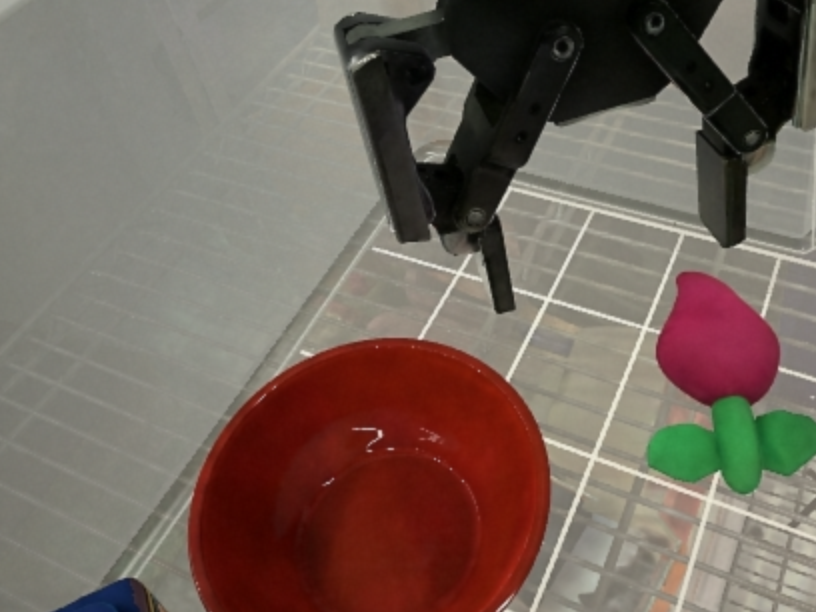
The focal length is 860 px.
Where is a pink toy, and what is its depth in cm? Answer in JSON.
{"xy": [727, 353], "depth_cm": 42.4}
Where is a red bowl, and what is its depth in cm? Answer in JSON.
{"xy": [357, 513], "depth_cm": 42.5}
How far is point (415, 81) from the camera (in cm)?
22.5
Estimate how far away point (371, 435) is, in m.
0.45
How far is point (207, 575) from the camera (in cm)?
35.8
